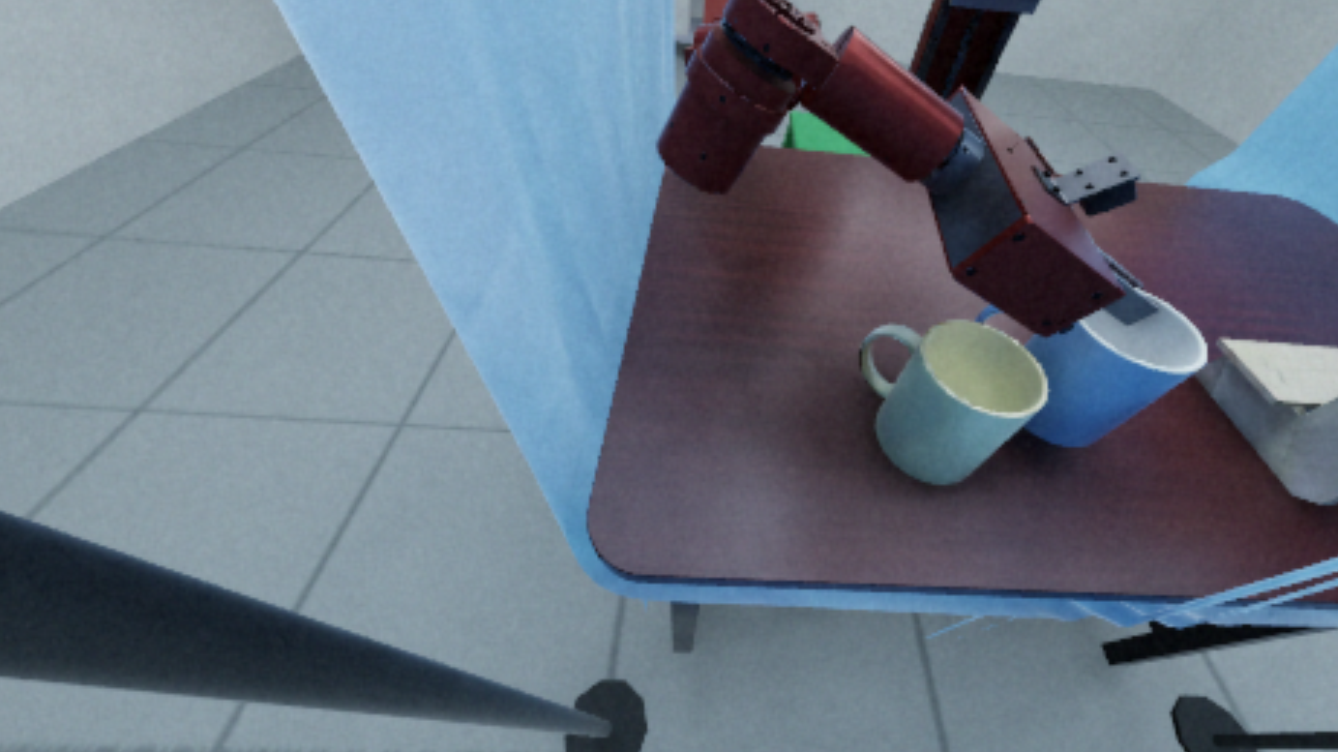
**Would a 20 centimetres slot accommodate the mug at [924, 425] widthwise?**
yes

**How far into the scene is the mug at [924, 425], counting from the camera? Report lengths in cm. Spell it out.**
thirty-one centimetres

